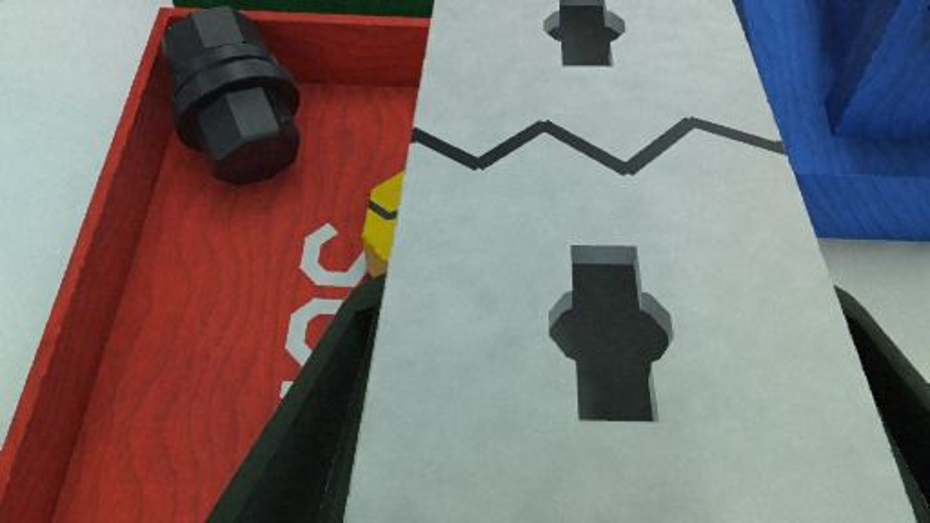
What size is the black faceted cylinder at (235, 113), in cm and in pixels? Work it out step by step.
Physical span ~ 5.3 cm
Edge pixels: (220, 7), (246, 185)
Span in the image = sqrt((246 - 220)**2 + (185 - 7)**2) = 180 px
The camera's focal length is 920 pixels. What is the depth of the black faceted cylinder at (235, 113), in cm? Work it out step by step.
Distance from the camera = focal length * physical span / span in the image = 920 * 5.3 / 180 = 27.1 cm
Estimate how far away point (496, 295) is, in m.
0.107
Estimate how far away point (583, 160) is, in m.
0.126
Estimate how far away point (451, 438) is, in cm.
9.2
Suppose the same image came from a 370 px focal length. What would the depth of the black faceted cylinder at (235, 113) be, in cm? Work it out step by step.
Distance from the camera = focal length * physical span / span in the image = 370 * 5.3 / 180 = 10.9 cm
